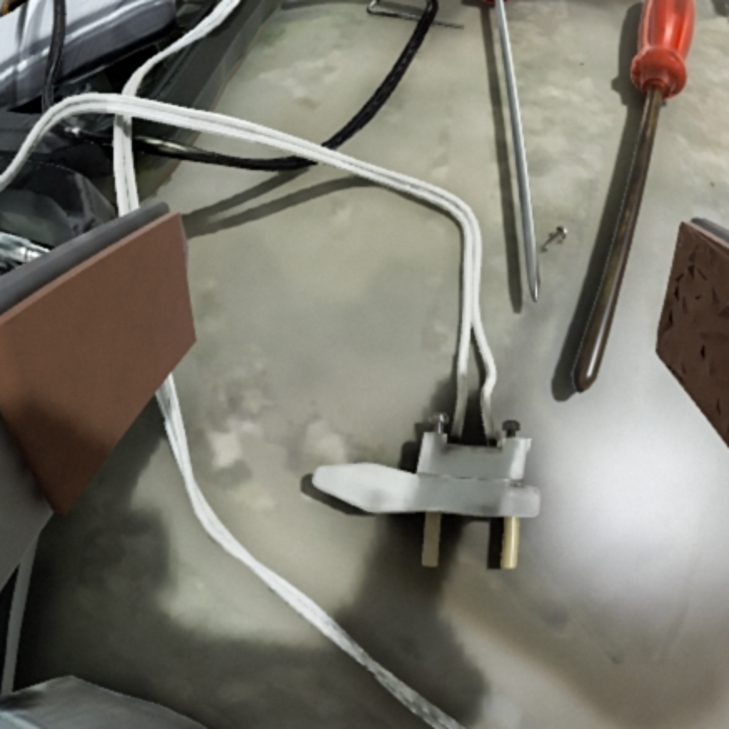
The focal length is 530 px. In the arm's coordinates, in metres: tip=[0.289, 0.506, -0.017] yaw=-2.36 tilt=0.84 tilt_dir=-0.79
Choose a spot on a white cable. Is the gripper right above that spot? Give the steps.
White cable: at (124, 186)
Going straight down, the gripper lands at: (422, 393)
Gap right in the image ~ -0.077 m
Gap up in the image ~ 0.034 m
Image right, in the arm's axes = (cos(yaw), sin(yaw)) = (cos(-2.36), sin(-2.36)) = (-0.710, -0.704)
Image up, in the arm's axes = (-sin(yaw), cos(yaw)) = (0.704, -0.710)
Move = gap right * image right + gap up * image up = -0.077 * (-0.710, -0.704) + 0.034 * (0.704, -0.710) = (0.079, 0.030) m
Goal = tip + move = (0.289, 0.506) + (0.079, 0.030) = (0.368, 0.536) m
Length of the move = sqrt(0.079**2 + 0.030**2) = 0.085 m
Lined up (within 0.02 m)? 0.085 >= 0.02, so no
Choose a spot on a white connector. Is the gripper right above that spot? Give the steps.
White connector: at (471, 482)
Going straight down, the gripper lands at: (422, 393)
Gap right in the image ~ 0.013 m
Gap up in the image ~ -0.027 m
Image right, in the arm's axes = (cos(yaw), sin(yaw)) = (cos(-2.36), sin(-2.36)) = (-0.710, -0.704)
Image up, in the arm's axes = (-sin(yaw), cos(yaw)) = (0.704, -0.710)
Move = gap right * image right + gap up * image up = 0.013 * (-0.710, -0.704) + (-0.027) * (0.704, -0.710) = (-0.028, 0.010) m
Goal = tip + move = (0.289, 0.506) + (-0.028, 0.010) = (0.261, 0.516) m
Length of the move = sqrt((-0.028)**2 + 0.010**2) = 0.030 m
Lined up (within 0.02 m)? 0.030 >= 0.02, so no
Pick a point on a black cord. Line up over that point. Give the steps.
Black cord: at (412, 44)
Going straight down, the gripper lands at: (422, 393)
Gap right in the image ~ -0.007 m
Gap up in the image ~ 0.151 m
Image right, in the arm's axes = (cos(yaw), sin(yaw)) = (cos(-2.36), sin(-2.36)) = (-0.710, -0.704)
Image up, in the arm's axes = (-sin(yaw), cos(yaw)) = (0.704, -0.710)
Move = gap right * image right + gap up * image up = -0.007 * (-0.710, -0.704) + 0.151 * (0.704, -0.710) = (0.111, -0.102) m
Goal = tip + move = (0.289, 0.506) + (0.111, -0.102) = (0.400, 0.404) m
Length of the move = sqrt(0.111**2 + (-0.102)**2) = 0.151 m
Lined up already (within 0.02 m)? 0.151 >= 0.02, so no
